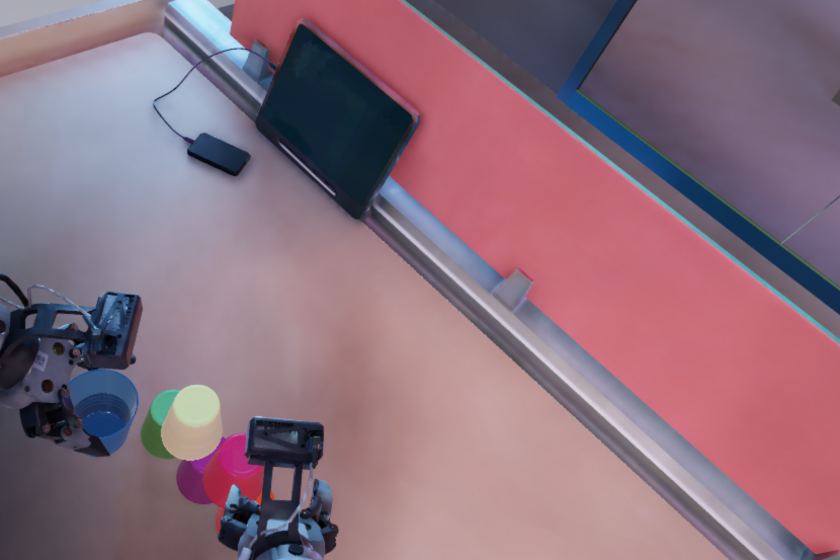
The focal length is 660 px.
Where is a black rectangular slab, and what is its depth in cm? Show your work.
Pixel: (217, 157)
Edges: (183, 137), (244, 166)
Size in pixels = √((244 - 183)² + (166 - 137)²) = 68 px
True size ≈ 13.1 cm
Depth = focal length × true size / size in pixels = 660 × 13.1 / 68 = 127.1 cm
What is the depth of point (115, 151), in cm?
122.0
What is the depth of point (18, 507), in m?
0.830
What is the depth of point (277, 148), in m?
1.333
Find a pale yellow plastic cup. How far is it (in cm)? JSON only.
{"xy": [194, 427], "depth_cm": 78.4}
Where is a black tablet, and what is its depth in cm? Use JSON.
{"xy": [346, 113], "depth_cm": 120.9}
